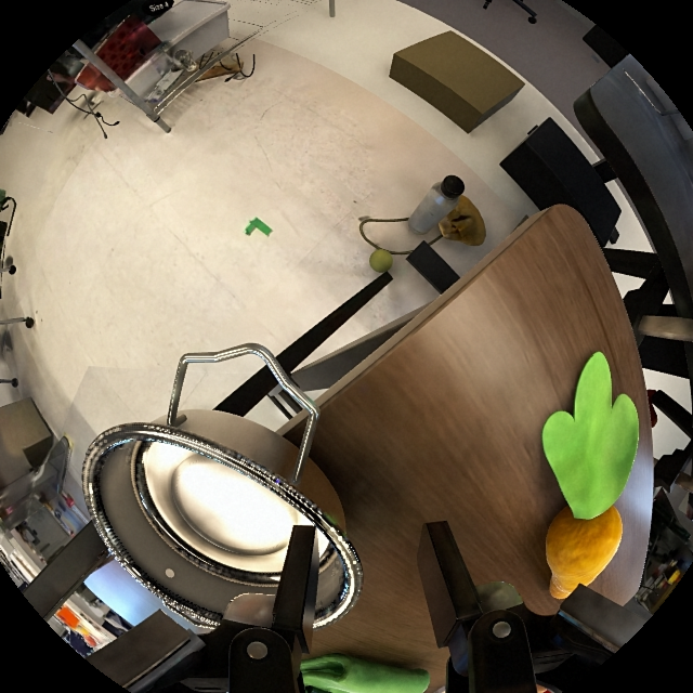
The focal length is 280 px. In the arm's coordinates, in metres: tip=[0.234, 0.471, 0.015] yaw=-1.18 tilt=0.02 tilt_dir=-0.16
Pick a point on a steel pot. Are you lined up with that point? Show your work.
Steel pot: at (204, 480)
Spot straight below the gripper: (365, 513)
Offset right in the image ≈ -0.060 m
Offset up in the image ≈ 0.012 m
Image right, in the arm's axes = (cos(yaw), sin(yaw)) = (cos(-1.18), sin(-1.18)) = (0.381, -0.925)
Image up, in the arm's axes = (-sin(yaw), cos(yaw)) = (0.925, 0.381)
Move = offset right × image right + offset up × image up = -0.060 × (0.381, -0.925) + 0.012 × (0.925, 0.381) = (-0.012, 0.060) m
Goal = tip + move = (0.234, 0.471) + (-0.012, 0.060) = (0.222, 0.531) m
Length of the move = √((-0.012)² + 0.060²) = 0.061 m
Lined up (within 0.02 m)? 0.061 ≥ 0.02, so no
